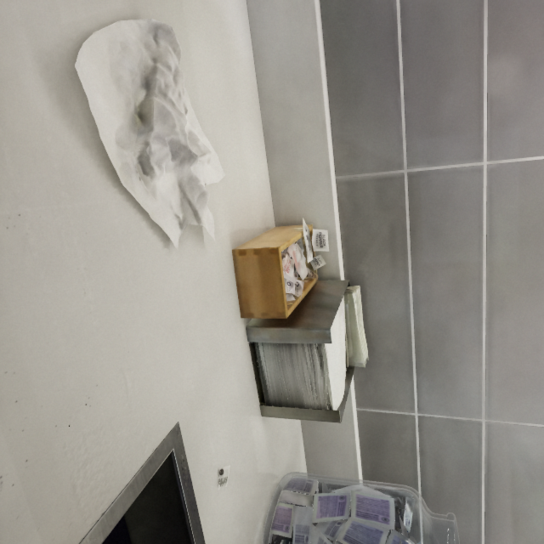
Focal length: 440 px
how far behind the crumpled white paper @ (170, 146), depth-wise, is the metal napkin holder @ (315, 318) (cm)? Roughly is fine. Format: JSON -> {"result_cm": 20}
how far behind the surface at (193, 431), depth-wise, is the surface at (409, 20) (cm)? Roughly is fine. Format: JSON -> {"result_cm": 13}
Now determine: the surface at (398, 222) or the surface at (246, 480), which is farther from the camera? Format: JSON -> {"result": "surface at (398, 222)"}
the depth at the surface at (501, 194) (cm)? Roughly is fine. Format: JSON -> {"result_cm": 60}
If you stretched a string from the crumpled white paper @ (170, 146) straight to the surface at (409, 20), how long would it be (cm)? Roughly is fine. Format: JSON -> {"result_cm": 40}
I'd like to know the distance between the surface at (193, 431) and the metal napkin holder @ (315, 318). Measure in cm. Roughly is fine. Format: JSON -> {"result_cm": 21}
